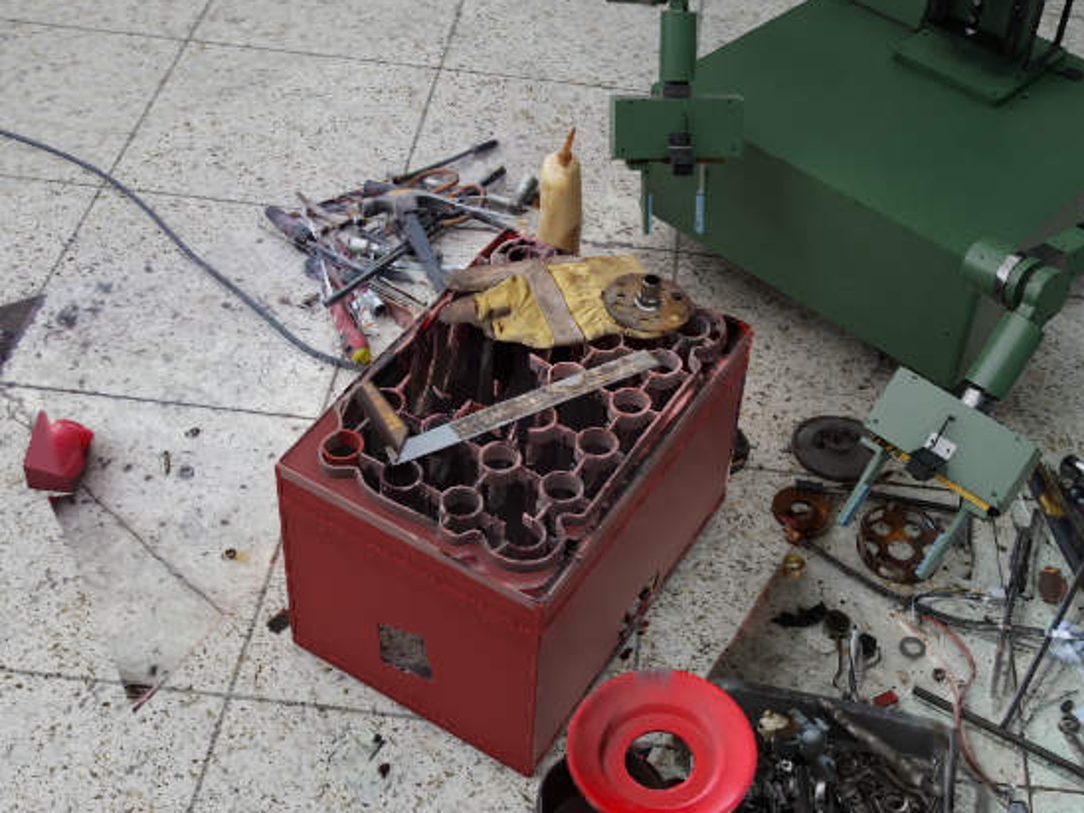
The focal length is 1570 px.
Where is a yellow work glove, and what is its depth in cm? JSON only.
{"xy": [552, 291], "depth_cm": 160.8}
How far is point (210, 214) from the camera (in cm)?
213.8
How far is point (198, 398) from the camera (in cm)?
186.9
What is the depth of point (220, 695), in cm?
155.7
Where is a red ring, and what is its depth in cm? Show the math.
Position in the image: (657, 699)
Endpoints: (565, 739), (755, 739)
Size in pixels = 755 - 565 = 190 px
Actual size ≈ 16.2 cm
Depth = focal length × actual size / size in pixels = 1570 × 16.2 / 190 = 133.9 cm
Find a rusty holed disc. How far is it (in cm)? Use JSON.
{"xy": [893, 517], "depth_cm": 180.7}
